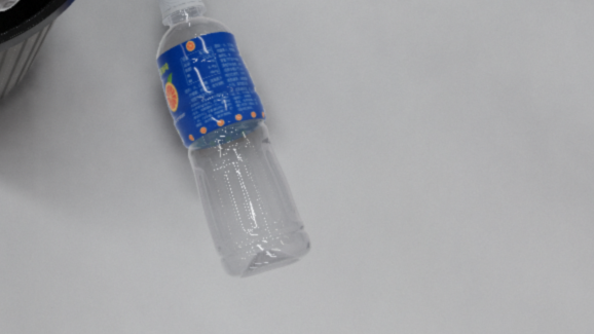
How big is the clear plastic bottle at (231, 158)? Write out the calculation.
Real span: about 20.0 cm
Edges: (178, 5), (271, 270)
Span in the image = sqrt((271 - 178)^2 + (270 - 5)^2) = 281 px
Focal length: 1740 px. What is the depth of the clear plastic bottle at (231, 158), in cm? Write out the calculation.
Distance = focal length * real span / span in the image = 1740 * 20.0 / 281 = 123.8 cm
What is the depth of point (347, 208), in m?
1.268
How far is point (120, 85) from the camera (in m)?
1.278
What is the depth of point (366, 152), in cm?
128.3
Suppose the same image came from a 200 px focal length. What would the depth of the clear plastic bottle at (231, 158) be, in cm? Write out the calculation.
Distance = focal length * real span / span in the image = 200 * 20.0 / 281 = 14.2 cm
